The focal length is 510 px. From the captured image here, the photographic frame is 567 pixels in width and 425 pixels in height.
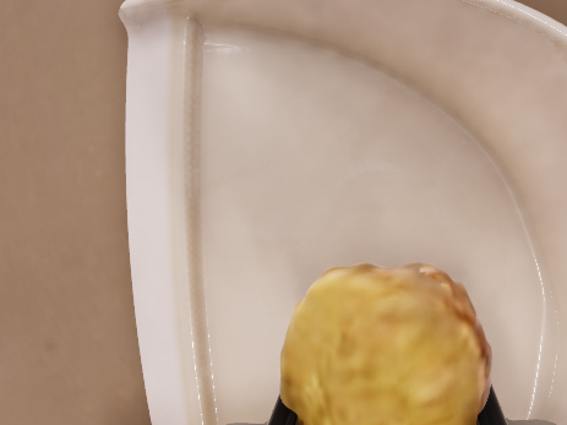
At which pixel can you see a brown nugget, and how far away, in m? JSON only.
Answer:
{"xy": [405, 338], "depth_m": 0.098}

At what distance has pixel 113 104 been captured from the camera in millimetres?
164

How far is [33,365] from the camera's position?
19.0 cm

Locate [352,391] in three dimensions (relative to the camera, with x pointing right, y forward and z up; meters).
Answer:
(0.013, 0.099, -0.036)

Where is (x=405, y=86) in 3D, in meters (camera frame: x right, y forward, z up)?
(0.035, 0.141, 0.036)

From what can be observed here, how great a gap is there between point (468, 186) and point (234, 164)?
0.070 metres

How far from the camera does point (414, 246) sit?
0.488ft

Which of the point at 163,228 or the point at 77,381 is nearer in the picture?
the point at 163,228

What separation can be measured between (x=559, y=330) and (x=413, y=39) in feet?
0.328

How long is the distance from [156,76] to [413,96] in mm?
79

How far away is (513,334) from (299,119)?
0.311 feet

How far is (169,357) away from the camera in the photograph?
0.169 m

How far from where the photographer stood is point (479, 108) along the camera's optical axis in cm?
13.0

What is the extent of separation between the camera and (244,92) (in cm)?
15.1

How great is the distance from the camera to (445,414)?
96 mm

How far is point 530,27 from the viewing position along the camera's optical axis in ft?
0.301

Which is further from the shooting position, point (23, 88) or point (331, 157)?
point (23, 88)

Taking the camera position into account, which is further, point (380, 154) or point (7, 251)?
point (7, 251)
